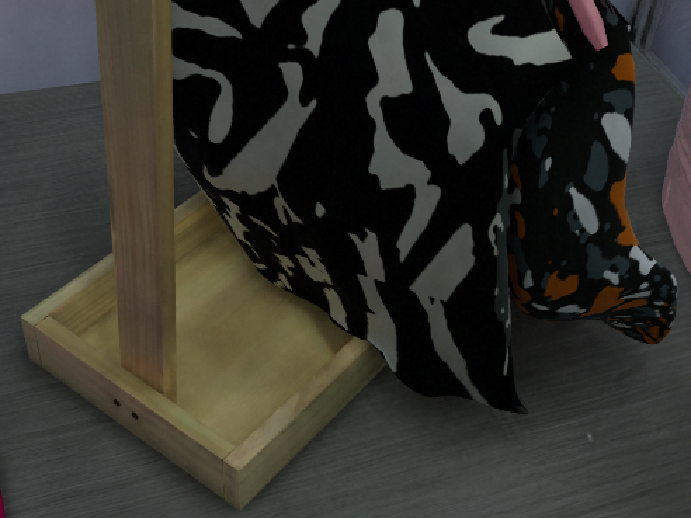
(1) Which is nearest the camera out of the point at 690,426 and the point at 163,139?
A. the point at 163,139
B. the point at 690,426
Solution: A
(2) does the wooden clothes rack located at 191,333 sit closer to the lens than the point at 636,223 does
A. No
B. Yes
Solution: B
(3) So how far away from us is the point at 443,152 in this picture?
A. 12.8in
B. 57.6in
C. 122.3in
D. 27.2in
Solution: D
(4) i need the depth for the point at 129,508
A. 93.0in
B. 33.1in
C. 55.4in
D. 19.7in
Solution: B
(5) Say which is more distant from the camera: the point at 249,444 or the point at 259,292.
A. the point at 259,292
B. the point at 249,444
Solution: A
